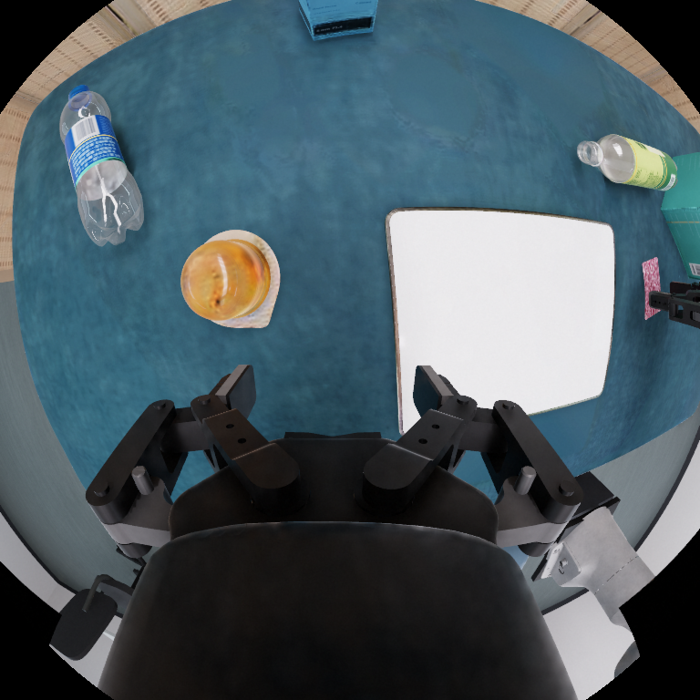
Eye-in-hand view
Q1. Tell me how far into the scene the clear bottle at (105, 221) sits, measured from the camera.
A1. Approximately 165 mm.

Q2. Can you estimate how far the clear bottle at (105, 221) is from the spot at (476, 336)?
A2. Approximately 351 mm.

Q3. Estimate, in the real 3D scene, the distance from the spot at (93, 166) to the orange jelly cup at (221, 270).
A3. Approximately 180 mm.

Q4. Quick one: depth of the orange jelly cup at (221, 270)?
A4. Approximately 186 mm.

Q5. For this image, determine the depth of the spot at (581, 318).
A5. Approximately 258 mm.

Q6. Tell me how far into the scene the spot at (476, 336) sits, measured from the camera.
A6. Approximately 259 mm.

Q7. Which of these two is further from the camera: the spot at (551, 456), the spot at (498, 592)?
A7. The spot at (551, 456).

